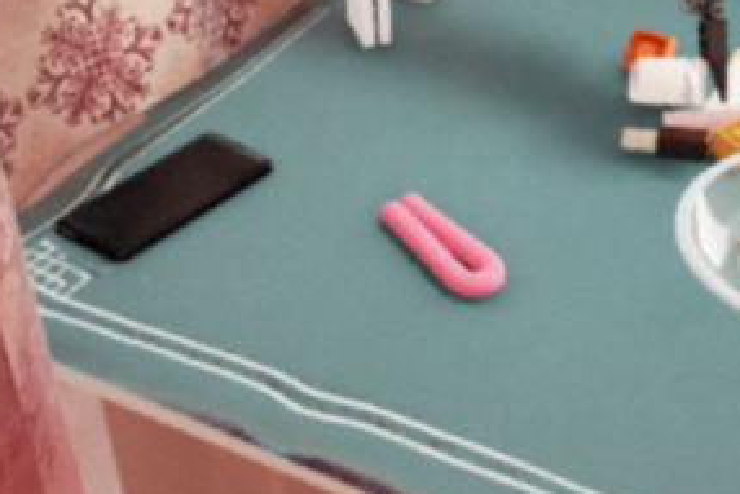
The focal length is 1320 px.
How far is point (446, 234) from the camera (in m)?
0.931
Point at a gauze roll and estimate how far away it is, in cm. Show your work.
Position in the image: (684, 81)
Edges: (628, 81), (705, 81)
Apparent size = 705 - 628 = 77 px
True size ≈ 6.1 cm
Distance from the camera = focal length × true size / apparent size = 1320 × 6.1 / 77 = 104.6 cm
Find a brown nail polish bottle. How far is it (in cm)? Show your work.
Position in the image: (681, 148)
Edges: (657, 141), (708, 146)
Apparent size = √((708 - 657)² + (146 - 141)²) = 51 px
True size ≈ 3.6 cm
Distance from the camera = focal length × true size / apparent size = 1320 × 3.6 / 51 = 93.2 cm
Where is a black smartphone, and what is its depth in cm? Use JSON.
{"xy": [122, 228], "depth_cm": 99.4}
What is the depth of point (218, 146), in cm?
107.4
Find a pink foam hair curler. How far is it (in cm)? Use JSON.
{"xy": [399, 218], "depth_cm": 95.1}
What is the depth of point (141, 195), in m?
1.029
